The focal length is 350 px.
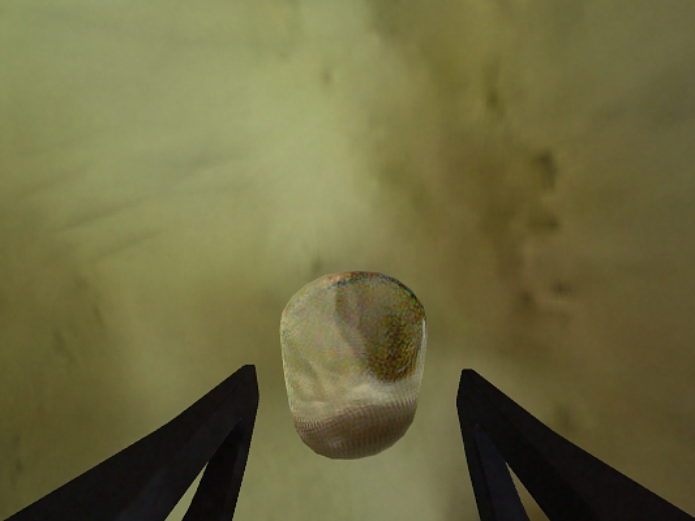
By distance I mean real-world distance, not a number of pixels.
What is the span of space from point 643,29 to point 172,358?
0.167 meters

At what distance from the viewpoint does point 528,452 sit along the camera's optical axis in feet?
0.211

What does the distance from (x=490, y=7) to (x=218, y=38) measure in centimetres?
9.1

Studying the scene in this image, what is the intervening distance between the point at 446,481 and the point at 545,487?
0.098 metres

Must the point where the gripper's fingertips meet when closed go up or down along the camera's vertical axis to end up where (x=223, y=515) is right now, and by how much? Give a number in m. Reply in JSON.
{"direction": "down", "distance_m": 0.023}

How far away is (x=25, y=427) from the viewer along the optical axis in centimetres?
12.9

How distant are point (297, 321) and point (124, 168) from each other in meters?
0.081

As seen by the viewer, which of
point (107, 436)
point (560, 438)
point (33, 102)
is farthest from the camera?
point (107, 436)

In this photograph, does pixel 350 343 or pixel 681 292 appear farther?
pixel 350 343

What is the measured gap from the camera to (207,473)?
0.280ft

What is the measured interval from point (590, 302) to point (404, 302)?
0.056 m

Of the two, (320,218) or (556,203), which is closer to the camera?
(556,203)

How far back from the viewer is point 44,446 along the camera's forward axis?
12.6 cm

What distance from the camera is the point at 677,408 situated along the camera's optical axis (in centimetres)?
8.5

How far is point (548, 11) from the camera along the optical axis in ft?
0.340

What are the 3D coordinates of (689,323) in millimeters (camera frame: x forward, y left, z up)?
(80, -79, -15)

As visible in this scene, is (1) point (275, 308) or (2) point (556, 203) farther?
(1) point (275, 308)

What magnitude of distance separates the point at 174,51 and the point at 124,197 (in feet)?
0.173

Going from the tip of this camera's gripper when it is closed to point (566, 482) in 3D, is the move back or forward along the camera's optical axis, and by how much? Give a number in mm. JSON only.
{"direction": "back", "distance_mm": 50}

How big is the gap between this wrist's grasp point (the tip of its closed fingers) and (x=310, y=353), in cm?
2.1

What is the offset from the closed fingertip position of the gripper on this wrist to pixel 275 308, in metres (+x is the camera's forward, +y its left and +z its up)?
(0.037, 0.032, 0.017)

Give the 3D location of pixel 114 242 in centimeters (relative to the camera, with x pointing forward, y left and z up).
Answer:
(11.7, 7.8, 0.6)

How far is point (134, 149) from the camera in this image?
0.123 meters

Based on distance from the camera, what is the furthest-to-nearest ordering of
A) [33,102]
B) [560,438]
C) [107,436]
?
1. [107,436]
2. [33,102]
3. [560,438]

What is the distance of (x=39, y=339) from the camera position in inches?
5.00

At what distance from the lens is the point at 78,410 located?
128 mm

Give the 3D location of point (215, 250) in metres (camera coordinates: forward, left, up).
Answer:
(0.127, 0.048, 0.004)
